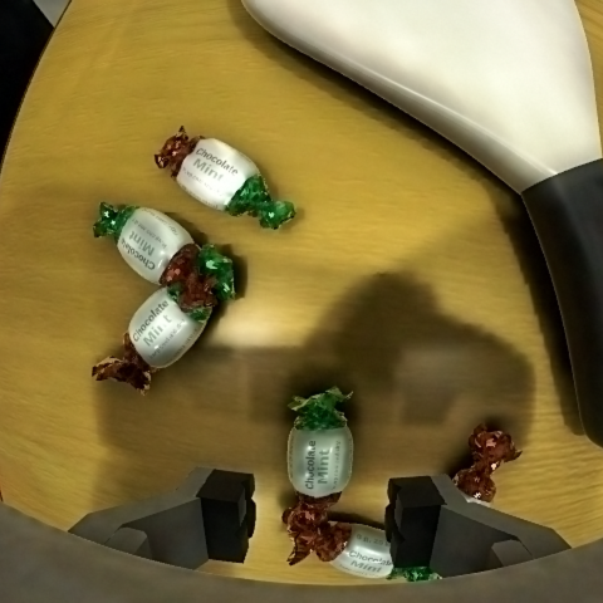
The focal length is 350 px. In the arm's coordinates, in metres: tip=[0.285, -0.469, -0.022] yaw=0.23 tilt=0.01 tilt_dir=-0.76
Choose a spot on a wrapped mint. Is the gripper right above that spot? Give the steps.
Wrapped mint: at (317, 489)
Where the gripper would land: (321, 478)
Error right in the picture ≈ -0.001 m
Error up in the picture ≈ -0.005 m
Picture right, in the arm's axes = (cos(yaw), sin(yaw)) = (cos(0.23), sin(0.23)) = (0.974, 0.228)
Picture up, in the arm's axes = (-sin(yaw), cos(yaw)) = (-0.228, 0.974)
Move = error right × picture right + error up × picture up = -0.001 × (0.974, 0.228) + (-0.005) × (-0.228, 0.974) = (0.000, -0.005) m
New position = tip + move = (0.285, -0.469) + (0.000, -0.005) = (0.285, -0.474) m
Length of the move = √(0.000² + (-0.005)²) = 0.005 m
Lined up (within 0.02 m)? 0.005 < 0.02, so yes
